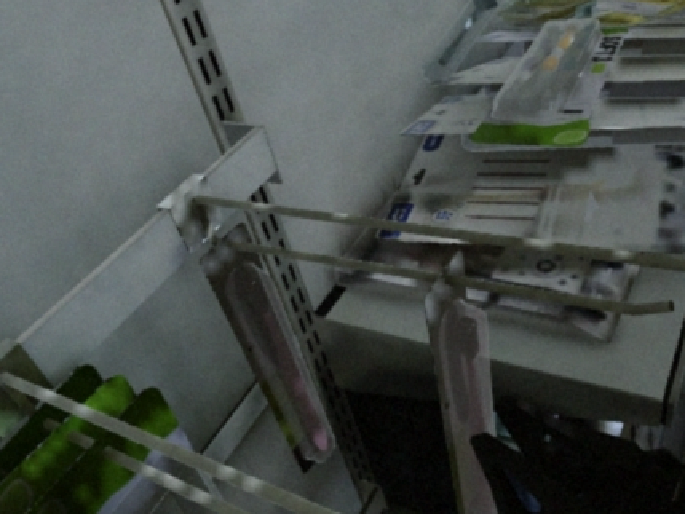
- nearest to cam (the hanging slim pack near (x=299, y=414)|the wire hook near (x=192, y=213)): the wire hook
- the spot at (x=144, y=34) depth estimate: 0.394 meters
- farther from viewpoint the spot at (x=128, y=114) vs the spot at (x=591, y=363): the spot at (x=591, y=363)
- the spot at (x=101, y=94) distance from viewpoint: 0.376 meters
- depth at the spot at (x=371, y=134): 0.615 meters
- the spot at (x=633, y=506) distance to camera: 0.348 meters
